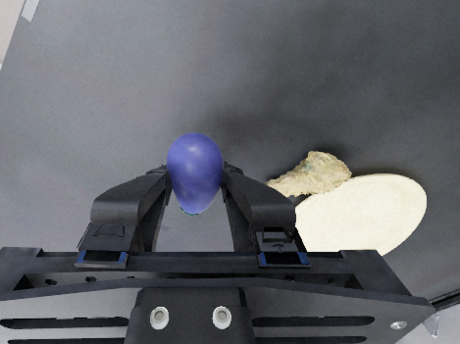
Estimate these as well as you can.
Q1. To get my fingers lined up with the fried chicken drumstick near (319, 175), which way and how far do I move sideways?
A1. 117 millimeters right to line up with the fried chicken drumstick.

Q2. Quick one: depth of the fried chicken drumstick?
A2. It's 216 millimeters away.

